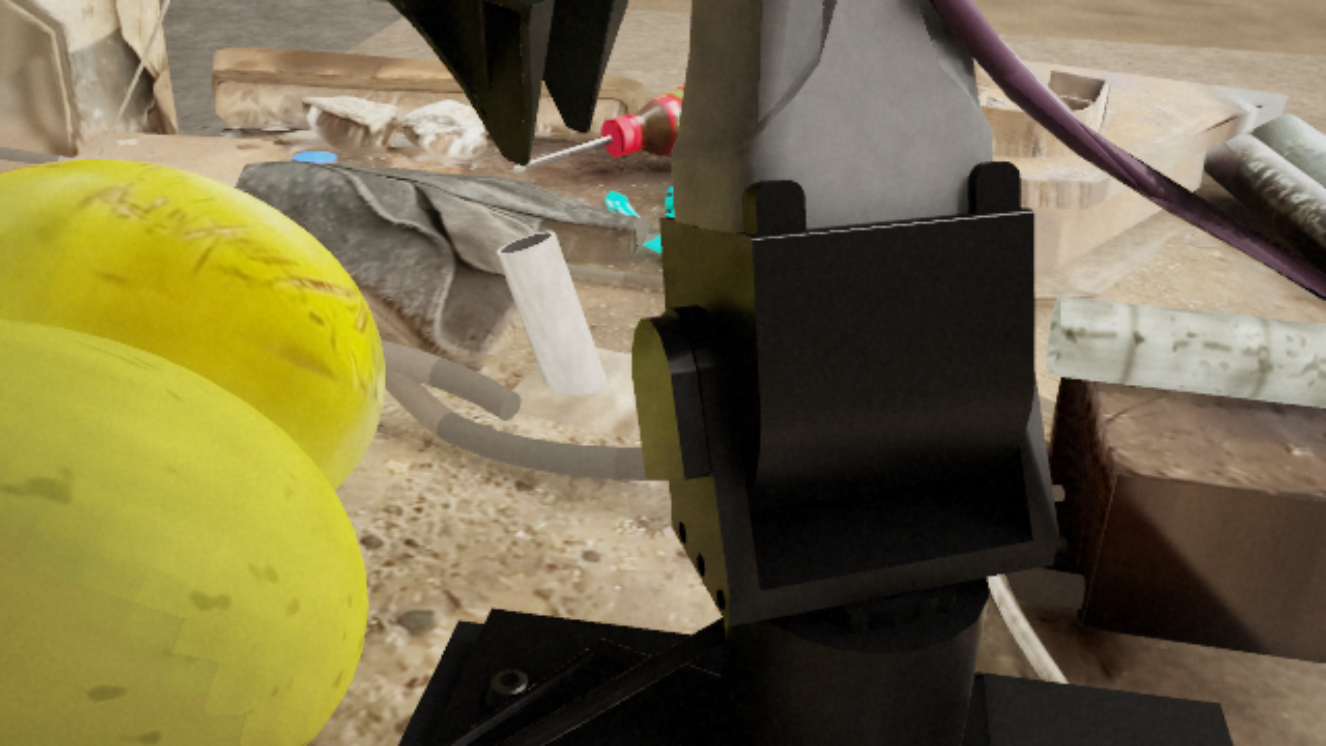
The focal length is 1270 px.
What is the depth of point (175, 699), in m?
0.34
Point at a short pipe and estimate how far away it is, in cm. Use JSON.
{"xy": [543, 297], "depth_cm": 62.1}
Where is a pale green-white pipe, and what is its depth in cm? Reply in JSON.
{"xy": [1200, 357], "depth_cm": 50.0}
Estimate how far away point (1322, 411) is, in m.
0.51
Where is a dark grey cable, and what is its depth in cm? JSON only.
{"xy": [473, 438], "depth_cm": 58.5}
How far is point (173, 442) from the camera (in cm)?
35.5
